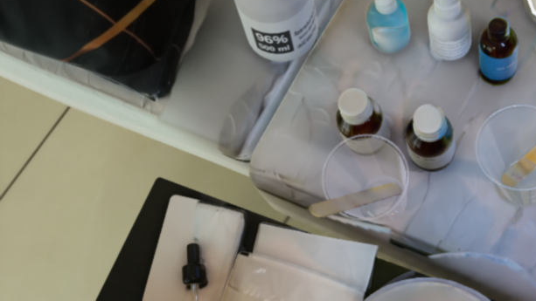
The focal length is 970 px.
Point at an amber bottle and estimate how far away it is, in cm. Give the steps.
Location: (505, 57)
Opposite edges: (479, 54), (517, 54)
Span in pixels = 517 - 479 = 38 px
Physical span: about 3.4 cm
Depth = focal length * physical span / span in pixels = 970 * 3.4 / 38 = 86.8 cm
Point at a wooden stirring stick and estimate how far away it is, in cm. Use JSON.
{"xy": [393, 189], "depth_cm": 85.4}
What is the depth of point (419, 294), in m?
0.77
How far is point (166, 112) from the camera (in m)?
0.95
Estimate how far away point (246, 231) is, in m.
0.86
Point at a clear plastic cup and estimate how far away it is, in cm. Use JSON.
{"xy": [373, 161], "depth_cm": 84.2}
